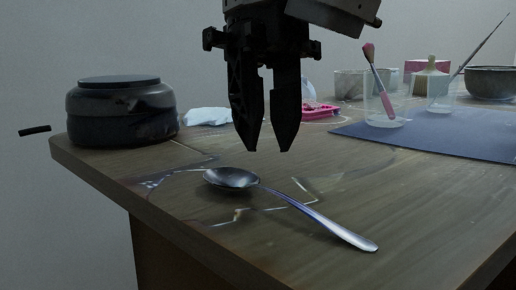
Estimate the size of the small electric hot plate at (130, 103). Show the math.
Physical size ≈ 13.4 cm
Edges: (67, 113), (176, 106)
Size in pixels = sqrt((176 - 67)^2 + (113 - 106)^2) = 109 px
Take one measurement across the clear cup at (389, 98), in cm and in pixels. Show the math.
Physical size ≈ 6.6 cm
Edges: (363, 98), (411, 98)
Size in pixels = 411 - 363 = 48 px
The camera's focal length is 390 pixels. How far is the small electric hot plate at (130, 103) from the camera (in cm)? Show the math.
Depth = focal length * physical size / size in pixels = 390 * 13.4 / 109 = 47.9 cm
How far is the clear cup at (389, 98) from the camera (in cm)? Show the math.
Depth = focal length * physical size / size in pixels = 390 * 6.6 / 48 = 53.6 cm
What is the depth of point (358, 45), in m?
1.506
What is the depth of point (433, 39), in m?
1.903
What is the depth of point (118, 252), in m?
1.008
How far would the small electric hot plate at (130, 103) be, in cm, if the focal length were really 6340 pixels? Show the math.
Depth = focal length * physical size / size in pixels = 6340 * 13.4 / 109 = 779.4 cm
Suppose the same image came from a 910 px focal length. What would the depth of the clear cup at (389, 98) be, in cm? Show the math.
Depth = focal length * physical size / size in pixels = 910 * 6.6 / 48 = 125.1 cm
